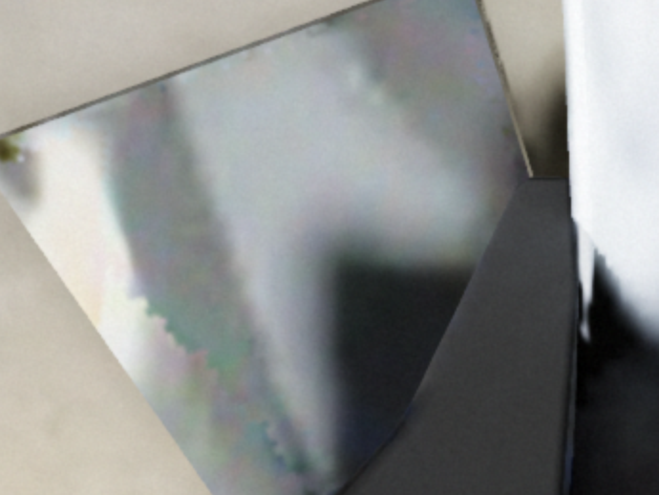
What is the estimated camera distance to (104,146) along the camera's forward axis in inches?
7.72

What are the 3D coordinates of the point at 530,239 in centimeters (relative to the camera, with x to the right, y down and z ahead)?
(1.1, 0.0, 11.2)

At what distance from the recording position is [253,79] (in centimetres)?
19.2

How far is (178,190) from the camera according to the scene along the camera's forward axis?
0.645ft

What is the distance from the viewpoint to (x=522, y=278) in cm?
10.7

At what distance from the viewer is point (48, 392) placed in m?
0.209

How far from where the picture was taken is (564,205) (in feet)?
0.383

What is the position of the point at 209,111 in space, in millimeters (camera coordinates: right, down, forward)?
(-12, -13, 194)

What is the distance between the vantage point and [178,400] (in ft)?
0.667

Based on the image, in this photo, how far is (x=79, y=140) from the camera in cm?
19.6

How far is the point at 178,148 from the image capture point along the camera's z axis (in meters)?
0.195
